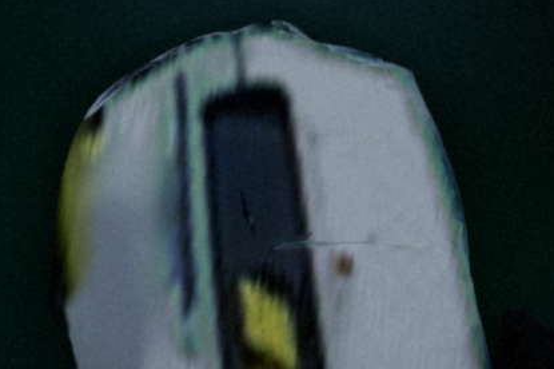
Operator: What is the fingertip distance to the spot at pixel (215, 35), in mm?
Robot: It's 50 millimeters.
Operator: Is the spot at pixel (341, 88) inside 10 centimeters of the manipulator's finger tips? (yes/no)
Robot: yes
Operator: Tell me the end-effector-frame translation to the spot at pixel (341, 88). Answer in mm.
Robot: In the end effector's own frame, reaching the spot at pixel (341, 88) takes a move of 22 millimeters right, 33 millimeters up and 23 millimeters forward.
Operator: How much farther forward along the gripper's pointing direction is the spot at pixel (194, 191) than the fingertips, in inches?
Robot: 0.3 inches.
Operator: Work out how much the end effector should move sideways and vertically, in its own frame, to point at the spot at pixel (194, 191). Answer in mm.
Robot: Move the gripper 1 millimeter to the left and 24 millimeters up.
